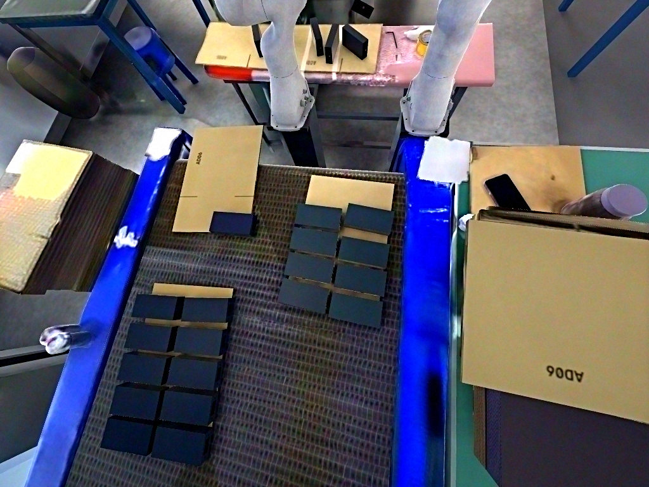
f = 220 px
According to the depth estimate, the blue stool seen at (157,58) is 69.8 in from the camera.
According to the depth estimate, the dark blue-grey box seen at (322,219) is 28.7 in from the camera.
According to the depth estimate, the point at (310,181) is 31.8 in from the camera.
